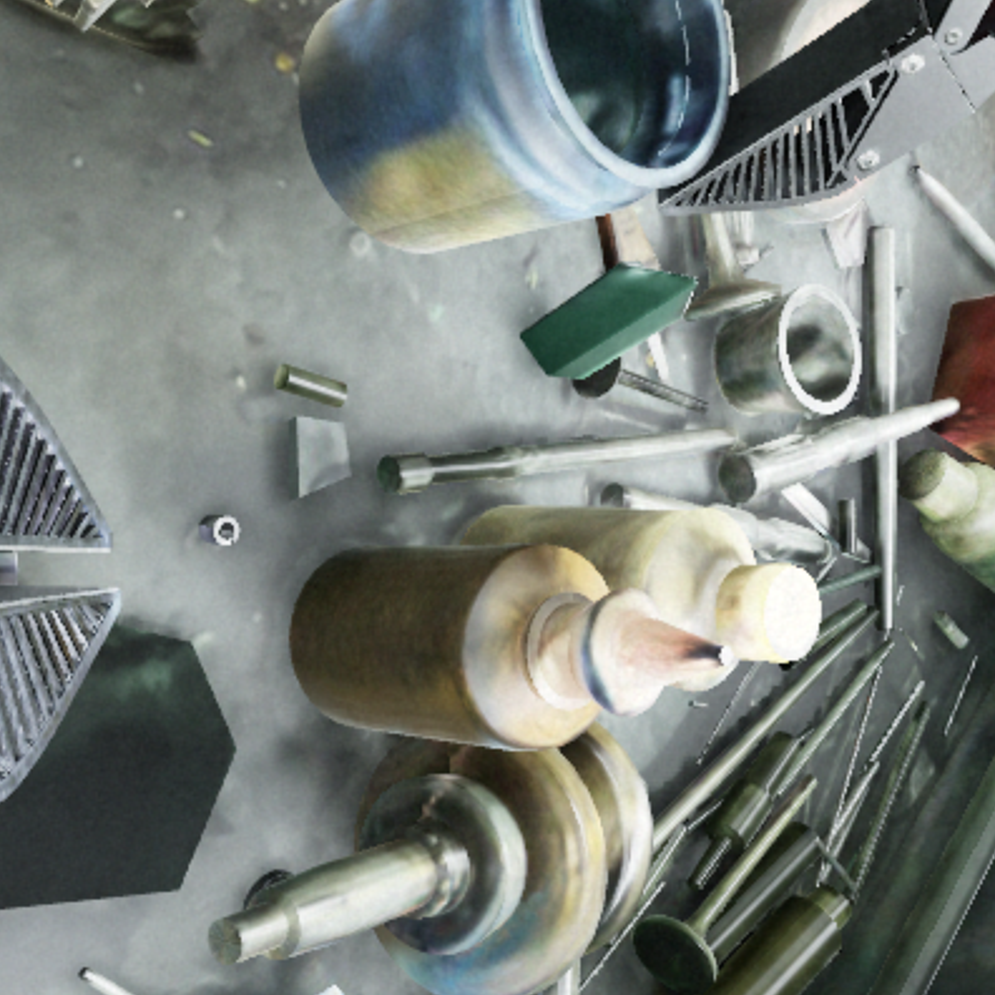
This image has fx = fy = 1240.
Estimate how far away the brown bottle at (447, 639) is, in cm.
34.2
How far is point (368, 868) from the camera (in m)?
0.328
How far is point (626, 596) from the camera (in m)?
0.308
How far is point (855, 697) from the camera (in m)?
0.588
